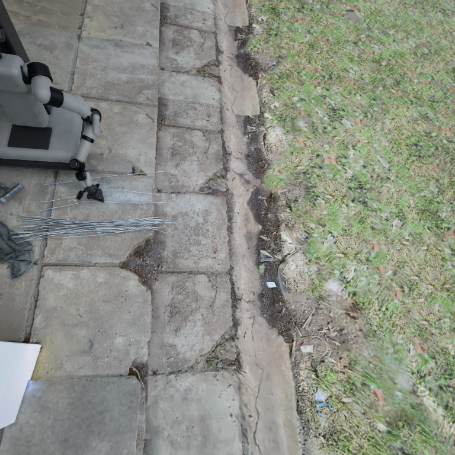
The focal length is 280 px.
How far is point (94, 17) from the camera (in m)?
2.262
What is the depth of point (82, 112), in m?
1.457
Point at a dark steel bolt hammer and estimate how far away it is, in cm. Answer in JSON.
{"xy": [7, 194], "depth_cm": 160.7}
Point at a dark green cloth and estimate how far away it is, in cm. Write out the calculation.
Location: (25, 258)
Edge pixels: (3, 260), (20, 237)
Size in pixels = sqrt((20 - 3)^2 + (260 - 237)^2) = 29 px
Actual size: about 14.8 cm
Depth = focal length * actual size / size in pixels = 280 * 14.8 / 29 = 142.9 cm
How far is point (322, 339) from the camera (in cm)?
194.4
